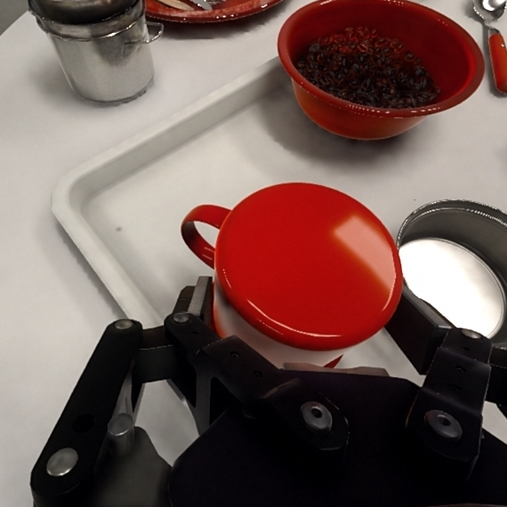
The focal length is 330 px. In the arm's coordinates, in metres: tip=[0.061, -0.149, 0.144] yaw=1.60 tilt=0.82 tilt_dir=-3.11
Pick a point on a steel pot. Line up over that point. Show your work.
Steel pot: at (88, 27)
Where the gripper would land: (276, 319)
Gap right in the image ≈ -0.156 m
Gap up in the image ≈ 0.208 m
Image right, in the arm's axes = (cos(yaw), sin(yaw)) = (cos(1.60), sin(1.60)) = (-0.029, 1.000)
Image up, in the arm's axes = (-sin(yaw), cos(yaw)) = (-1.000, -0.029)
Move = gap right · image right + gap up · image up = -0.156 · (-0.029, 1.000) + 0.208 · (-1.000, -0.029) = (-0.203, -0.162) m
Target = tip + move = (0.061, -0.149) + (-0.203, -0.162) = (-0.142, -0.311) m
Length of the move = √((-0.203)² + (-0.162)²) = 0.260 m
Lined up already (within 0.02 m)? 0.260 ≥ 0.02, so no
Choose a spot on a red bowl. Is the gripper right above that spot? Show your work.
Red bowl: at (318, 17)
Where the gripper would land: (276, 319)
Gap right in the image ≈ 0.037 m
Gap up in the image ≈ 0.274 m
Image right, in the arm's axes = (cos(yaw), sin(yaw)) = (cos(1.60), sin(1.60)) = (-0.029, 1.000)
Image up, in the arm's axes = (-sin(yaw), cos(yaw)) = (-1.000, -0.029)
Move = gap right · image right + gap up · image up = 0.037 · (-0.029, 1.000) + 0.274 · (-1.000, -0.029) = (-0.275, 0.029) m
Target = tip + move = (0.061, -0.149) + (-0.275, 0.029) = (-0.214, -0.120) m
Length of the move = √((-0.275)² + 0.029²) = 0.277 m
Lined up (within 0.02 m)? 0.277 ≥ 0.02, so no
